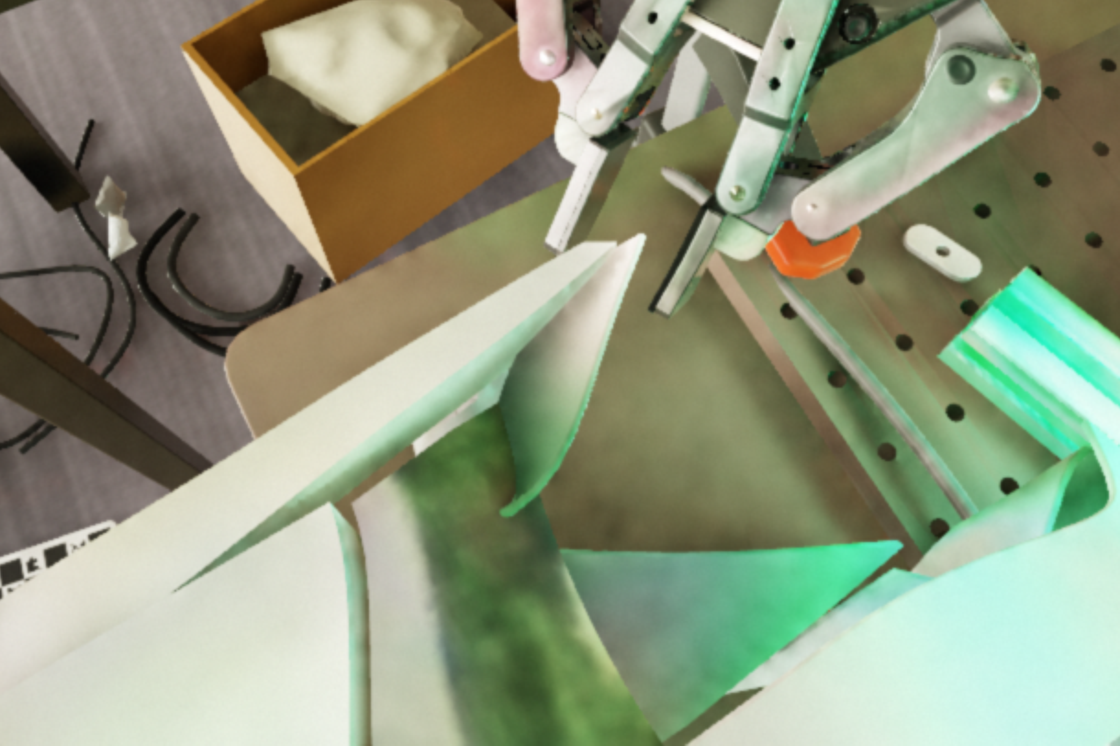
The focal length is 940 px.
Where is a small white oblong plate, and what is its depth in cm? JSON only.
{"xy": [924, 236], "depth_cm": 29.9}
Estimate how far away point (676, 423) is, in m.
0.29
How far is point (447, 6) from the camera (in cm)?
103.4
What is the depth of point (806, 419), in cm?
29.3
